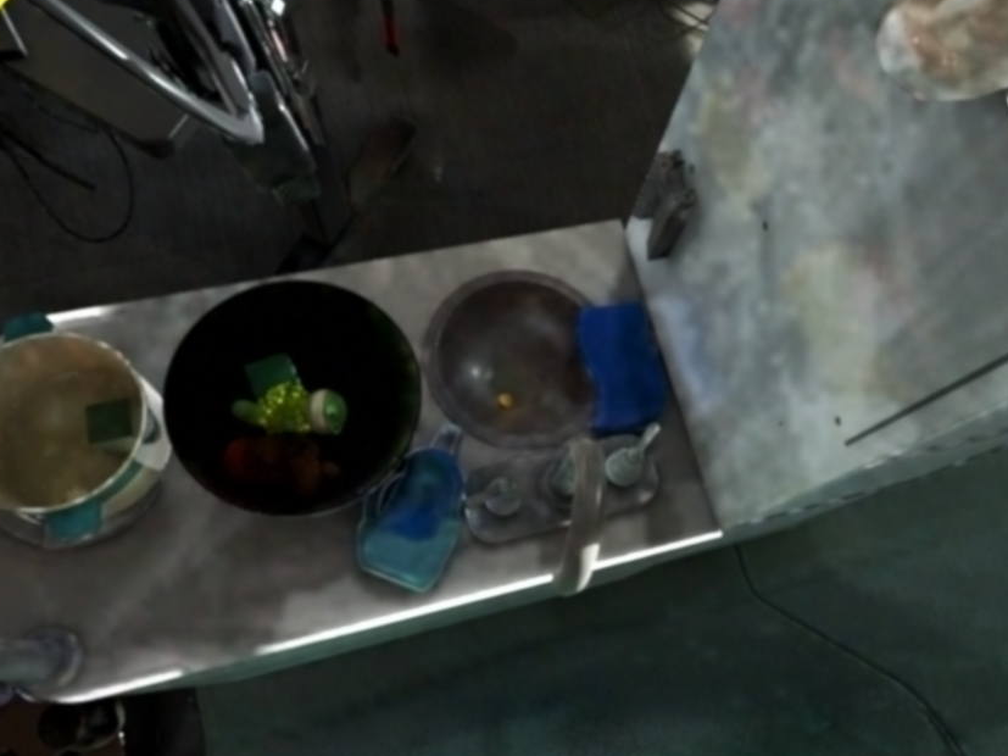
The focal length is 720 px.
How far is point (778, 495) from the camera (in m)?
0.491
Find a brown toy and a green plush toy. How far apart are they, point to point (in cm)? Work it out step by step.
Brown toy: pixel (285, 463), depth ≈ 50.8 cm
Green plush toy: pixel (274, 410), depth ≈ 51.0 cm
Gap in the image plane ≈ 3.9 cm
Depth gap = 51.0 - 50.8 = 0.2 cm
Distance = √(gap in the image plane² + depth gap²) = √(3.9² + 0.2²) = 3.9 cm
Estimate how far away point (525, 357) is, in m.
0.685
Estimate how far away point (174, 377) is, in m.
0.493
